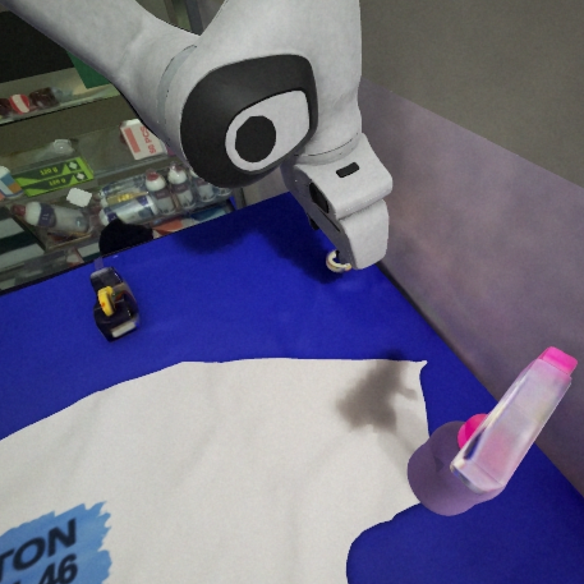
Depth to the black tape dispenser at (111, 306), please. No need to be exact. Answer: Approximately 16 in.
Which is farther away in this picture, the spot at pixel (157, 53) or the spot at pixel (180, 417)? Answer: The spot at pixel (180, 417) is further away.
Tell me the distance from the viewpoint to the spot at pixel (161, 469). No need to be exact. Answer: 12 in or so.
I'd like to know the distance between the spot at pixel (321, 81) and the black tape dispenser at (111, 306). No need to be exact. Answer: Roughly 14 in in a straight line.
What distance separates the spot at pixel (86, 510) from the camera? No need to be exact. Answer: It's about 12 in away.
